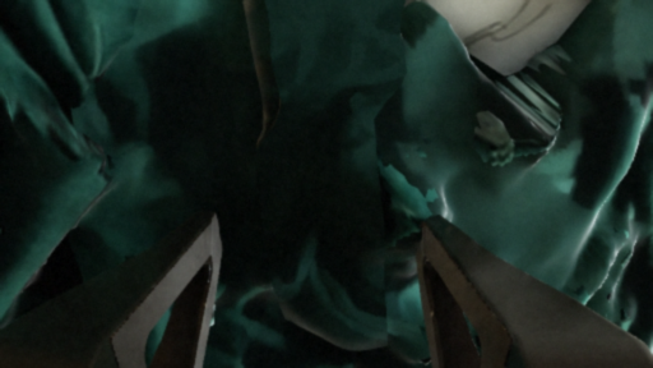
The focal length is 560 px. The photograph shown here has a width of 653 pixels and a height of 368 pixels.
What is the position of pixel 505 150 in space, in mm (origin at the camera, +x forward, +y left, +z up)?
(152, -49, 9)

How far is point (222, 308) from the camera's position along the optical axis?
182 mm

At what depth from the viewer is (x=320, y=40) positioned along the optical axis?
0.124 metres

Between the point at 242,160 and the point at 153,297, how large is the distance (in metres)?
0.063

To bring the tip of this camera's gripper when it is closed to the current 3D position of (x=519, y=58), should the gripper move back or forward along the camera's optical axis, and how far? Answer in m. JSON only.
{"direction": "forward", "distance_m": 0.024}

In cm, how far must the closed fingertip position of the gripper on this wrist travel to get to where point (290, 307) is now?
3.0

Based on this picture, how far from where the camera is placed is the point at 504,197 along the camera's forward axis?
0.160m

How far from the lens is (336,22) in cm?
12.1

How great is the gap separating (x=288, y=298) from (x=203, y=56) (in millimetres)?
72

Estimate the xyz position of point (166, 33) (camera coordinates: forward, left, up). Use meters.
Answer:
(0.142, 0.041, 0.038)

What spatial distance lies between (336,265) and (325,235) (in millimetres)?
11

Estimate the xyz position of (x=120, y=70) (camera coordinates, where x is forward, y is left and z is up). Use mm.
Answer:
(145, 54, 29)

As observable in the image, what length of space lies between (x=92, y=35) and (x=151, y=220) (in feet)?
0.174

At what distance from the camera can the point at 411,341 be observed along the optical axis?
0.174m

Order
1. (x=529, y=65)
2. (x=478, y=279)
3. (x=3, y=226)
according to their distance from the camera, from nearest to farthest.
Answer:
(x=478, y=279), (x=3, y=226), (x=529, y=65)

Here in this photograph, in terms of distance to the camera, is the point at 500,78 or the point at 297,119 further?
the point at 500,78

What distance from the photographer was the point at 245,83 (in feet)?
0.500

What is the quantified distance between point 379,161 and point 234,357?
89 mm

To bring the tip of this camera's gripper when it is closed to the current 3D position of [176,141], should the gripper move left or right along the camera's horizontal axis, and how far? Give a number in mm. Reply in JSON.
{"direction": "left", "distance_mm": 40}

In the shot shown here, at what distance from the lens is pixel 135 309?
0.301 feet

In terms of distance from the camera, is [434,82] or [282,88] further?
[434,82]

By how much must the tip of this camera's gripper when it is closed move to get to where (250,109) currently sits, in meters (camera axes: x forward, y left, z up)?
(0.002, 0.019, 0.033)

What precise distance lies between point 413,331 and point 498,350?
8.6 cm

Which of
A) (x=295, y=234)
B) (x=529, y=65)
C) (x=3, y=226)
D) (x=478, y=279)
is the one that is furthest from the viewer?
(x=529, y=65)

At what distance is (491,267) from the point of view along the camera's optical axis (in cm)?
10.8

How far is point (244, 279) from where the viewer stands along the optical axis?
0.170 metres

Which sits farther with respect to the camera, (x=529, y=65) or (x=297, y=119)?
(x=529, y=65)
